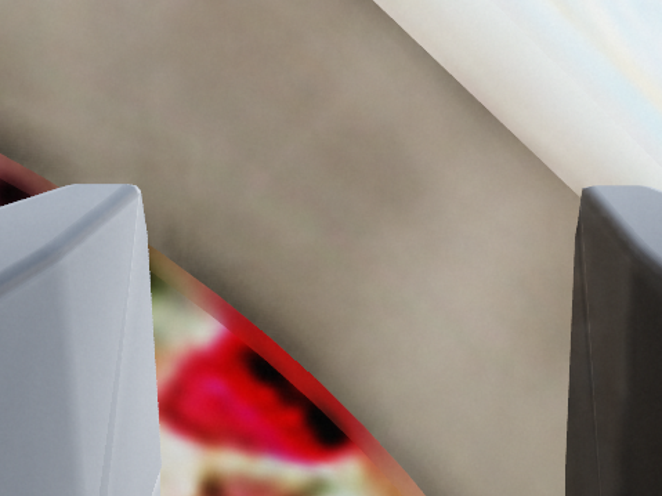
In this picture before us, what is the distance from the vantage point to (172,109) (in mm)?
152

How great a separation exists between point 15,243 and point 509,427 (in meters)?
0.12

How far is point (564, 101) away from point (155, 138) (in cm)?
4.3

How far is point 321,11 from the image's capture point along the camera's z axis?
5.80 inches

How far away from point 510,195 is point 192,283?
2.7 centimetres

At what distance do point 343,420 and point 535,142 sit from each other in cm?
3.4

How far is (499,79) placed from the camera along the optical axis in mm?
119

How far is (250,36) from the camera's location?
0.489 feet

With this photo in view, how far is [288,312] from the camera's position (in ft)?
0.53

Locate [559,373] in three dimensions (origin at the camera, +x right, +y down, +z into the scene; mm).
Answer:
(18, 10, 163)

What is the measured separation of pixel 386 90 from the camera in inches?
5.91

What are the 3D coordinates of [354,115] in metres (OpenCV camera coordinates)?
(0.002, -0.010, 0.152)

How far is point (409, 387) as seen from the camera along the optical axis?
16.3cm

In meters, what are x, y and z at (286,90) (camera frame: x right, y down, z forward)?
(-0.003, -0.012, 0.151)

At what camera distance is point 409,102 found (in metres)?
0.15

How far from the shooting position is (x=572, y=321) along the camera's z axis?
2.86 inches
